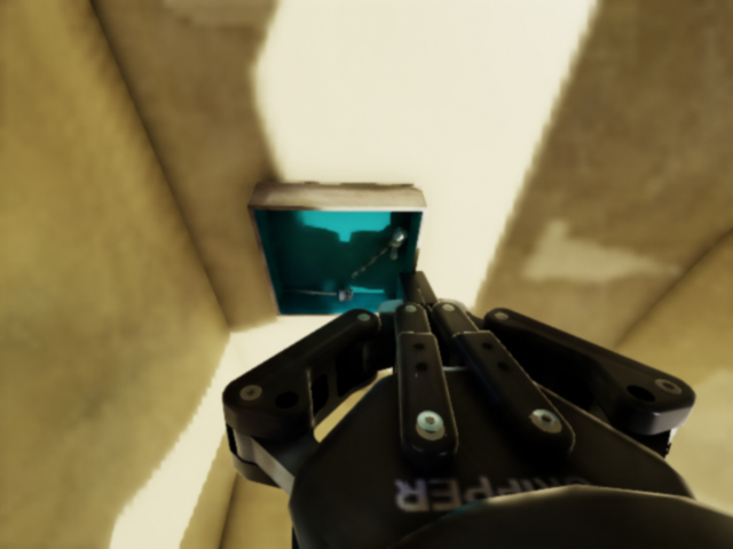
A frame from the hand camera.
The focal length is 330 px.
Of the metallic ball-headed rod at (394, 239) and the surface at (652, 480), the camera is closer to the surface at (652, 480).
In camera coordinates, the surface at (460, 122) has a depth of 12.8cm.
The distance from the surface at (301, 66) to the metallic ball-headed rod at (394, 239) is 7.7cm.
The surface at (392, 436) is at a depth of 7.4cm.
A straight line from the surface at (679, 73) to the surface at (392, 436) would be 15.9cm long.
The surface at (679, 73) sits 11.8cm from the camera.
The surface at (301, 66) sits 11.4cm from the camera.
